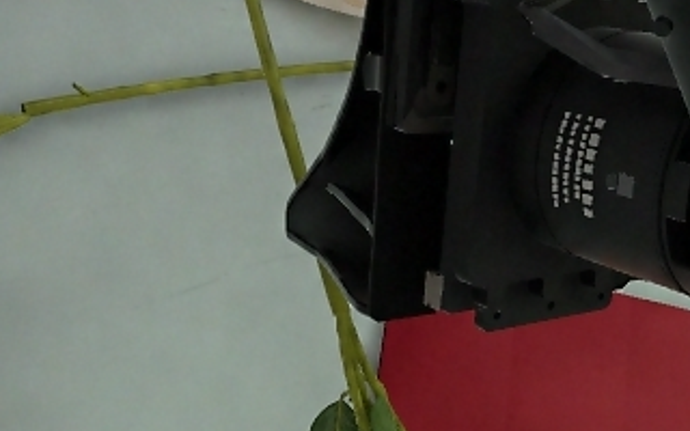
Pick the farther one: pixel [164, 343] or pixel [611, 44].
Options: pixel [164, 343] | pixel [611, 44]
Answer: pixel [164, 343]
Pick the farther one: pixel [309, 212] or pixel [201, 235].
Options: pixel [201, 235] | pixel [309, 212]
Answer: pixel [201, 235]
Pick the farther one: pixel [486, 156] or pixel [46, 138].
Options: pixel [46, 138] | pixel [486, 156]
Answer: pixel [46, 138]
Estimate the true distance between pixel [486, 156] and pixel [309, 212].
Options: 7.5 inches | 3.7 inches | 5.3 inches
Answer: 3.7 inches
